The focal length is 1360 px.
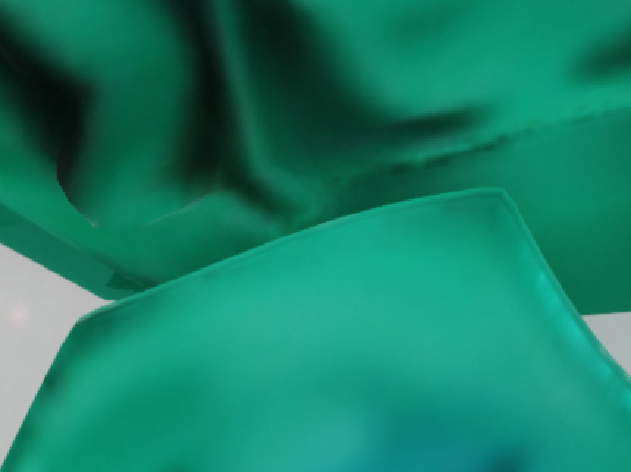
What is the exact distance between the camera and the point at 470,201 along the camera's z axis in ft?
0.41

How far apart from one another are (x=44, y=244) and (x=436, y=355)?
2.02 inches

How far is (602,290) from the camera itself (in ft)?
0.48

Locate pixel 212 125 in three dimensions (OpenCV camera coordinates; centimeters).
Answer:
(-1.1, -1.1, 14.1)

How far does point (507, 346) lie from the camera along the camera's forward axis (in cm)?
12.3

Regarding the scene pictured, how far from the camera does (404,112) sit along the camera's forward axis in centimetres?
13.1

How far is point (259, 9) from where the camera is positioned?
13.4 cm

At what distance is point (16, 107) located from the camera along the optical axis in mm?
147

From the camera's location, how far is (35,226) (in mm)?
154

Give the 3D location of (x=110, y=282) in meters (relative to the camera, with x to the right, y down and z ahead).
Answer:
(-0.022, 0.005, 0.154)

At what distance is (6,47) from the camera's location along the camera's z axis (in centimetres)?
14.2

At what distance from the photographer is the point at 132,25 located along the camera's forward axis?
5.58 inches

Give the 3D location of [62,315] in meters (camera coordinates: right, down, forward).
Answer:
(-0.029, 0.009, 0.160)
